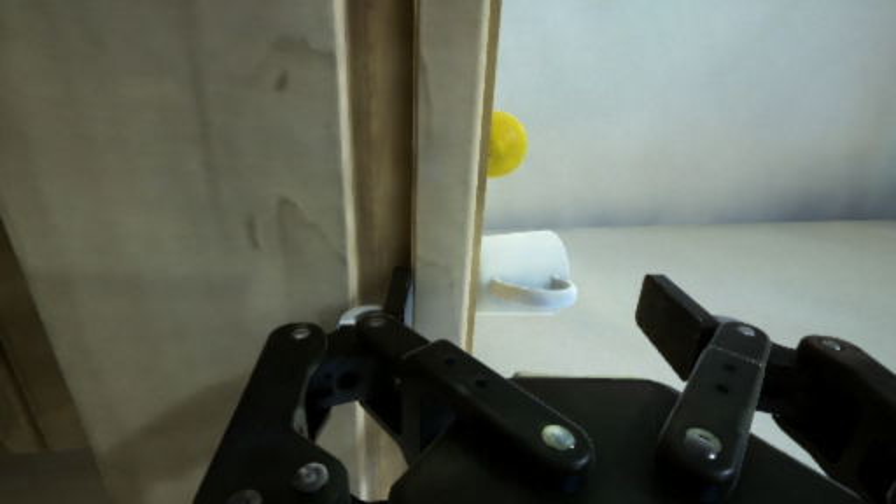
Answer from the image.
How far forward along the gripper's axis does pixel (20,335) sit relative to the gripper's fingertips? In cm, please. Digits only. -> 8.5
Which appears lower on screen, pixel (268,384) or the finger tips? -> pixel (268,384)
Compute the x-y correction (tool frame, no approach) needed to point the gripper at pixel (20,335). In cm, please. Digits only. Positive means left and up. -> 31.9, -8.4
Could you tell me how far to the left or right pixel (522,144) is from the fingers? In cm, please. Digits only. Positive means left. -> -4.4
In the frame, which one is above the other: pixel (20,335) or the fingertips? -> the fingertips
